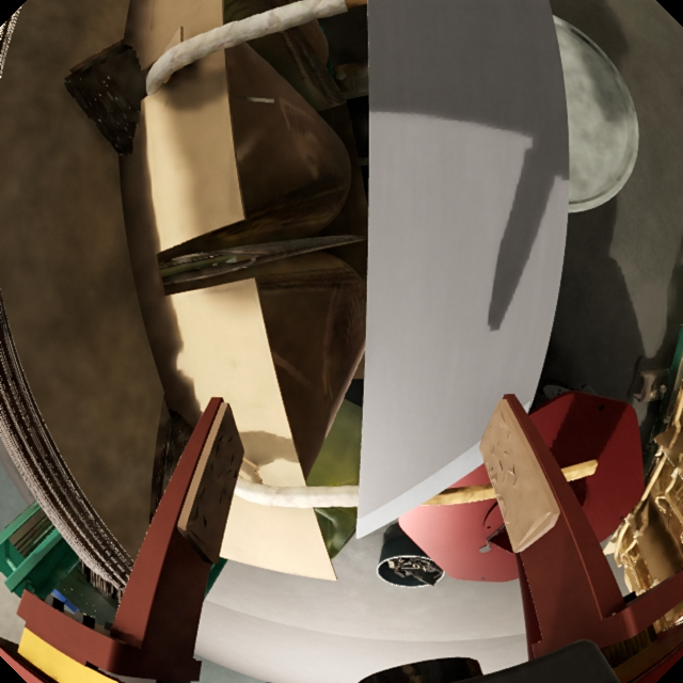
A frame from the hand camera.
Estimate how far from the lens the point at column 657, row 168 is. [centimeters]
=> About 42.6 centimeters from the camera.
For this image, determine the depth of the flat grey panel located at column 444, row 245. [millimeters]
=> Close to 98 millimeters.
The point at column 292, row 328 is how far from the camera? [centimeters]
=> Depth: 26.0 centimeters.
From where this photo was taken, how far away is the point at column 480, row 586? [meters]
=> Maybe 1.016 meters.
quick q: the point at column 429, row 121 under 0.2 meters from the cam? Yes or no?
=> yes
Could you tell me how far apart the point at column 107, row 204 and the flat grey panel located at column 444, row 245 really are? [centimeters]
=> It comes to 17.9 centimeters.
